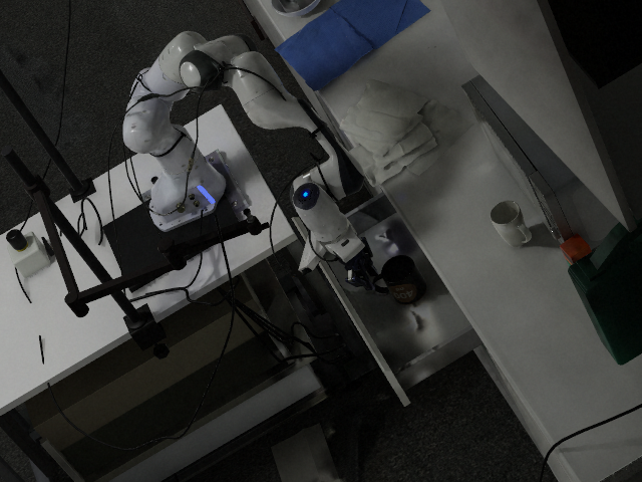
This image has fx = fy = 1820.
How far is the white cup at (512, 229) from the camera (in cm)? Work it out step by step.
Actual size ≈ 11.5 cm
Endpoints: (499, 202), (521, 245)
Size in pixels = √((521 - 499)² + (245 - 202)²) = 48 px
Distance = focal length · actual size / size in pixels = 1820 · 11.5 / 48 = 436.0 cm
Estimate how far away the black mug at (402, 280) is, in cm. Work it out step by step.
Actual size ≈ 12.3 cm
Endpoints: (383, 266), (423, 296)
Size in pixels = √((423 - 383)² + (296 - 266)²) = 50 px
Distance = focal length · actual size / size in pixels = 1820 · 12.3 / 50 = 447.7 cm
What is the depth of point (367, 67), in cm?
476.9
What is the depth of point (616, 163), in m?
3.351
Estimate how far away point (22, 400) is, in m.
4.727
